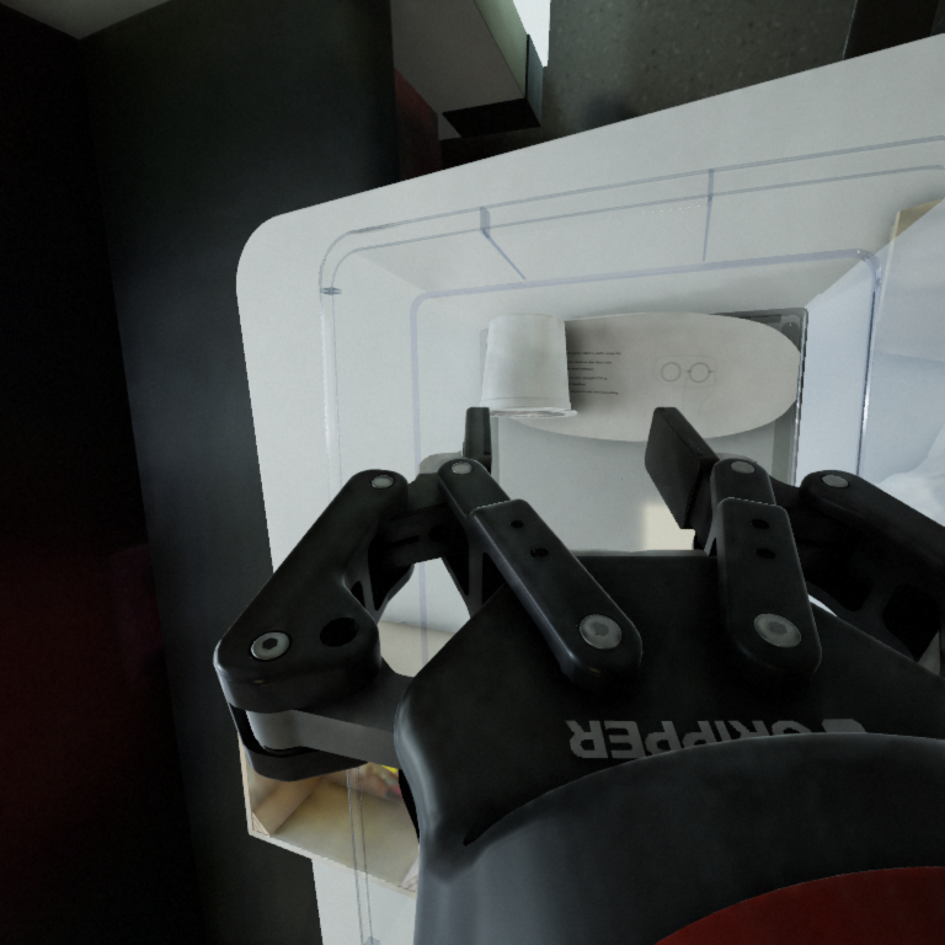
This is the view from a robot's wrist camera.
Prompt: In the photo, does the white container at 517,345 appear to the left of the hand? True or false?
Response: true

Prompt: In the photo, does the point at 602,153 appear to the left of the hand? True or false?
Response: false

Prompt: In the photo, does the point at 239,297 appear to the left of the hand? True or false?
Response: true

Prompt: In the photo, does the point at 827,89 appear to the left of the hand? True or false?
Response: false

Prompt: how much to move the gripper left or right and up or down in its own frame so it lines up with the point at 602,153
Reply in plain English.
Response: In the tool frame, pointing the fingers straight at the point at 602,153 calls for a shift of 0.033 meters to the right and 0.081 meters up.

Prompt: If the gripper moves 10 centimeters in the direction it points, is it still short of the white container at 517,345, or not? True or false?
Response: false

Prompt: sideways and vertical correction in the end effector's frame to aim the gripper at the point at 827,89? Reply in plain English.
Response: In gripper coordinates, pointing the fingers straight at the point at 827,89 calls for a shift of 0.119 meters to the right and 0.103 meters up.

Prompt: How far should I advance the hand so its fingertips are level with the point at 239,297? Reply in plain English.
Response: The approach depth from the fingertips to the point at 239,297 is about 0.211 meters.

